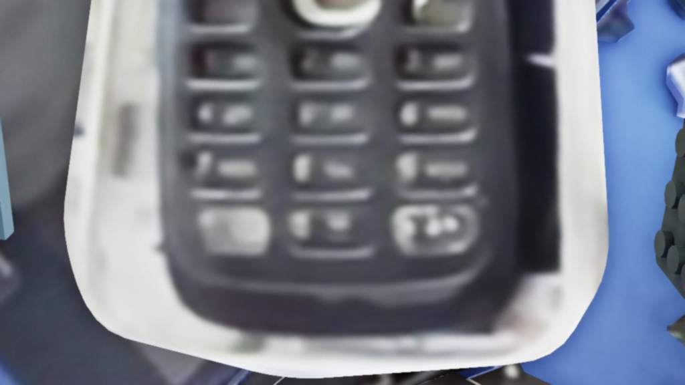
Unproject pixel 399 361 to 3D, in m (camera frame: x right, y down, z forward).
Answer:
(0.007, 0.020, 0.091)

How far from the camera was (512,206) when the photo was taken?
0.096m

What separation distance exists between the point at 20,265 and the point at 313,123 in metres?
0.045

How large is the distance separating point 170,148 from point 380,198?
27mm

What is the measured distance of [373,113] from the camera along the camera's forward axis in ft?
0.325

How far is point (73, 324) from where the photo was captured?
0.105 m

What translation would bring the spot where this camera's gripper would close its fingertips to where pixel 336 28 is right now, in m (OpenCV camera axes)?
(0.000, -0.014, 0.001)

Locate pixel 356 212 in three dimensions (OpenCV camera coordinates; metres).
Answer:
(0.002, 0.002, 0.096)

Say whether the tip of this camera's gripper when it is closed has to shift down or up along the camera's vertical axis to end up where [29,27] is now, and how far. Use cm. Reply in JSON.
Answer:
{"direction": "up", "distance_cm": 1.7}

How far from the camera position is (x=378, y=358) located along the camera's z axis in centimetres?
9.1

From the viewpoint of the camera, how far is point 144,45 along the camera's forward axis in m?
0.101

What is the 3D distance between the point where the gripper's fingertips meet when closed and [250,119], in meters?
0.011

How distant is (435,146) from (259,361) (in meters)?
0.034

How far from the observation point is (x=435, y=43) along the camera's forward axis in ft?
0.333

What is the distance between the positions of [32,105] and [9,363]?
0.036 metres

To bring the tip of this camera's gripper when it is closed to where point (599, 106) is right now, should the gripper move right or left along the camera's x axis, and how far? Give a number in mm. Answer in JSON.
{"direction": "right", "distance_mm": 34}

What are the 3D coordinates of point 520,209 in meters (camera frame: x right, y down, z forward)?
(0.022, 0.002, 0.096)

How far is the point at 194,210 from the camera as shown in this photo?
95mm

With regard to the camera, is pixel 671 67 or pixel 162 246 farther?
pixel 671 67

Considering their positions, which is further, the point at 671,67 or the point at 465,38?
the point at 671,67

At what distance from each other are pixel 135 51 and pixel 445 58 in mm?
40

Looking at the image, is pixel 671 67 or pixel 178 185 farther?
pixel 671 67

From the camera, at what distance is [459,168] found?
9.7 cm

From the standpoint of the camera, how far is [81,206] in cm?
9.5

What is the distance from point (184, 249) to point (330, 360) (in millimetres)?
22
